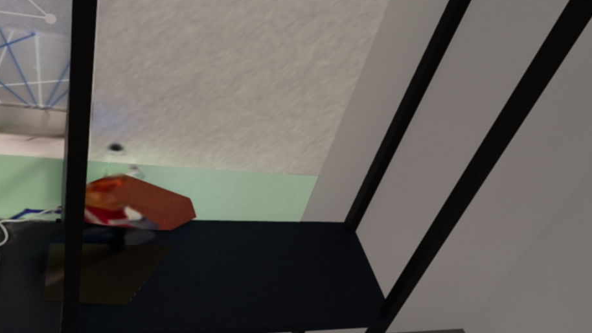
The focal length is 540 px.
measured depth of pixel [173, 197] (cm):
163
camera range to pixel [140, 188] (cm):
157
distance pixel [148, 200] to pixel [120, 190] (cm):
9
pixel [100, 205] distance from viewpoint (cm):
151
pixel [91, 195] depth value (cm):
148
